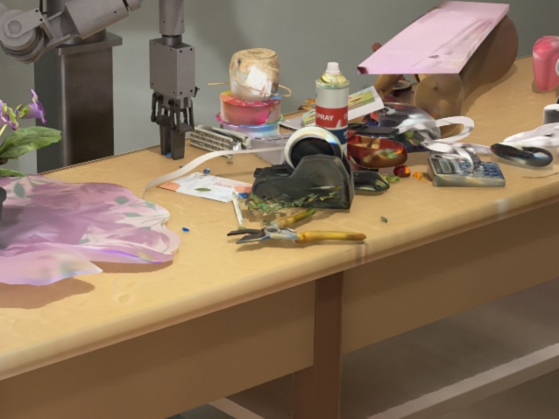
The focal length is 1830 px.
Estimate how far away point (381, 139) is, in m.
3.302
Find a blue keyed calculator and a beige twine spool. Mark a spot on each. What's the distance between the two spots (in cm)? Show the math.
Blue keyed calculator: pixel (484, 175), depth ~ 325.6 cm
Beige twine spool: pixel (257, 77), depth ~ 344.2 cm
Difference in the image plane ~ 44.1 cm
Depth difference = 344.2 - 325.6 = 18.6 cm
Total distance = sqrt(difference in the image plane**2 + depth difference**2) = sqrt(44.1**2 + 18.6**2) = 47.9 cm
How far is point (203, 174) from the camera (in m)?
3.304
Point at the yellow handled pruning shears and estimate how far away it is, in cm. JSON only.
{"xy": [278, 225], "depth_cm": 300.3}
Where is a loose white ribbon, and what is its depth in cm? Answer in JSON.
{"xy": [476, 161], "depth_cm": 329.3}
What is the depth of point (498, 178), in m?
3.251
